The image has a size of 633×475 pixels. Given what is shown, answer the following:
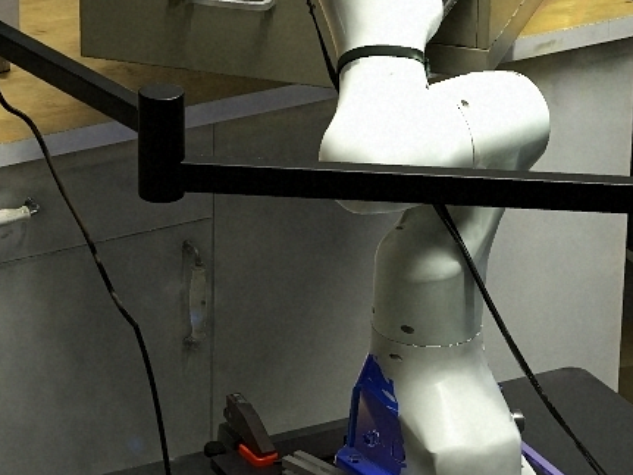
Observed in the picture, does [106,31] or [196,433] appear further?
[196,433]

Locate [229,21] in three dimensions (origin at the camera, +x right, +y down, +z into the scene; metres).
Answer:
(-0.093, -0.232, 3.872)

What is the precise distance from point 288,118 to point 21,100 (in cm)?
32.5

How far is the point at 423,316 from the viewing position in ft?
11.495

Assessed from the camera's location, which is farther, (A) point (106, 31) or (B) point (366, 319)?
(B) point (366, 319)

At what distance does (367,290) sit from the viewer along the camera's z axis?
14.505 ft

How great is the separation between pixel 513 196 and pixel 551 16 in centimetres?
159.5

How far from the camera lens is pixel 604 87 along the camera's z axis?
449.8cm

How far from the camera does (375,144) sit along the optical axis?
11.121ft

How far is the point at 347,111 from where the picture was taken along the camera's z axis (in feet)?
11.239

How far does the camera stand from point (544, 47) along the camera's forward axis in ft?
14.423

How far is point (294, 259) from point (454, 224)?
85.5 cm

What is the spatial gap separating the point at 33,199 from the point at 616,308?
2.938 feet

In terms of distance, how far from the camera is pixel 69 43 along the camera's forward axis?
432.9 cm

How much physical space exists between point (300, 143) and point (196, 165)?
4.617 ft

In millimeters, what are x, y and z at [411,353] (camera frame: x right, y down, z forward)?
(93, 113, 3520)

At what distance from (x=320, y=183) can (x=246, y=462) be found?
856 millimetres

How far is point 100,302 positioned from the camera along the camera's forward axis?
13.849 feet

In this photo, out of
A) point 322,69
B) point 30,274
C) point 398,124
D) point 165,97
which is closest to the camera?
point 165,97

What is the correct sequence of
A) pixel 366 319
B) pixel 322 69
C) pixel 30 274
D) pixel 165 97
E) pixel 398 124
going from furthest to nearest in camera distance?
pixel 366 319 > pixel 30 274 > pixel 322 69 > pixel 398 124 > pixel 165 97

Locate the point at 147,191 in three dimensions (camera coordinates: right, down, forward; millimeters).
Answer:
(-135, -36, 2888)

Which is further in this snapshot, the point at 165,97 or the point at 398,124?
the point at 398,124

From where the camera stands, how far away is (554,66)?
14.582 ft
